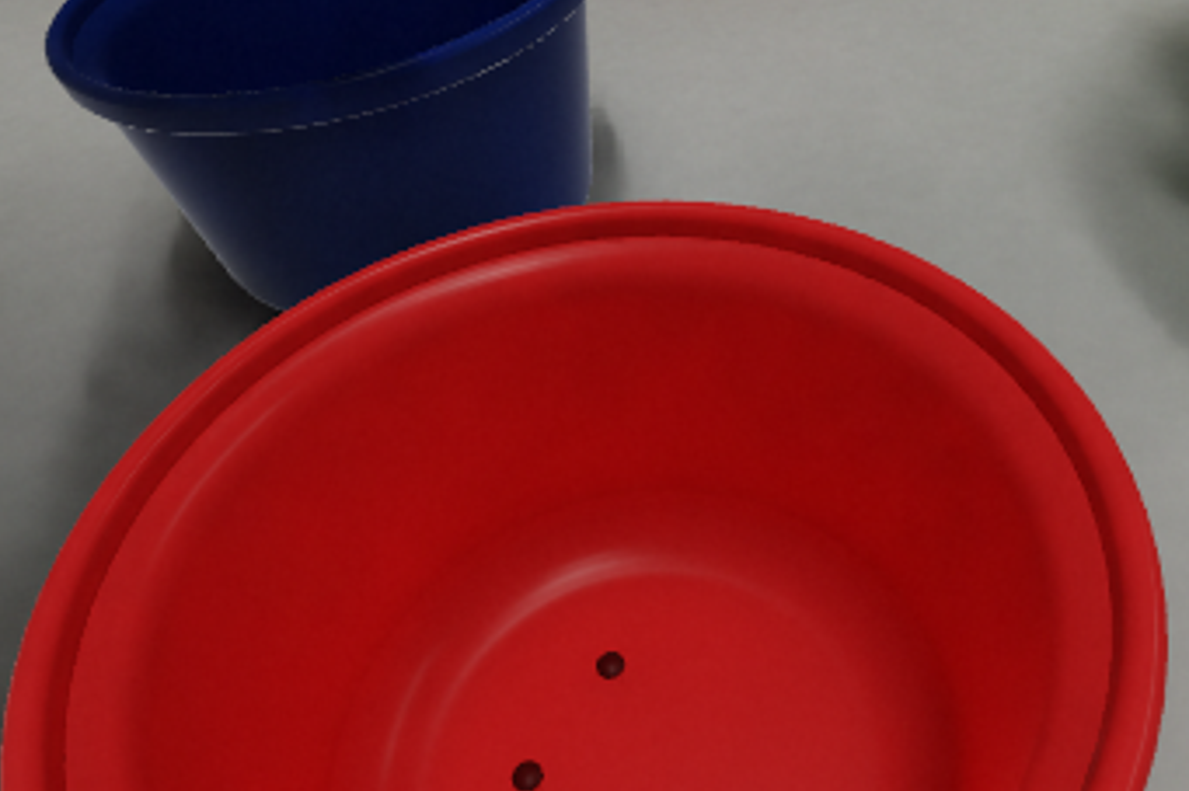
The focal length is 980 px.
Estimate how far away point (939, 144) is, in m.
0.160
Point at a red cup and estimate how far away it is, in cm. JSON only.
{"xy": [737, 541], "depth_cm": 10.4}
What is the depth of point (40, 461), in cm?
13.0
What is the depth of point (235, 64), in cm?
16.4
